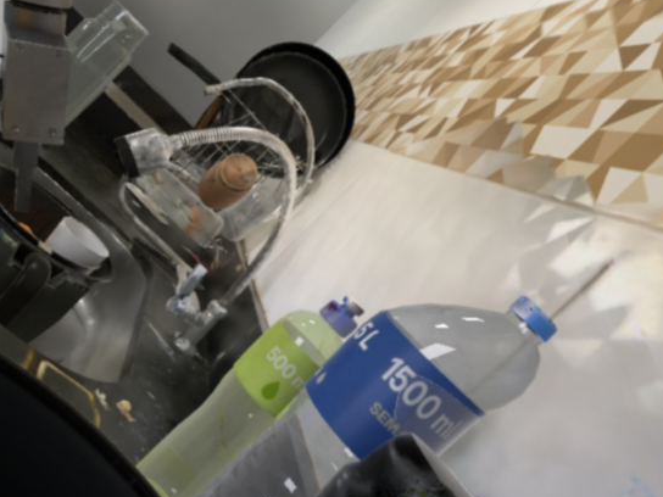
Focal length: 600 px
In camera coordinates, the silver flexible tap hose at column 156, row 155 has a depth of 60.0 centimetres.
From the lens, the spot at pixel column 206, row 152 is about 151.3 centimetres away.
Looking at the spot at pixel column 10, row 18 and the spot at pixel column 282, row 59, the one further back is the spot at pixel column 282, row 59.
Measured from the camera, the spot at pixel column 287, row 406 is 45.9 centimetres away.
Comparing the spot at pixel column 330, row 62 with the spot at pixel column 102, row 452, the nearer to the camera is the spot at pixel column 102, row 452.
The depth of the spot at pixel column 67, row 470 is 19.5 centimetres.
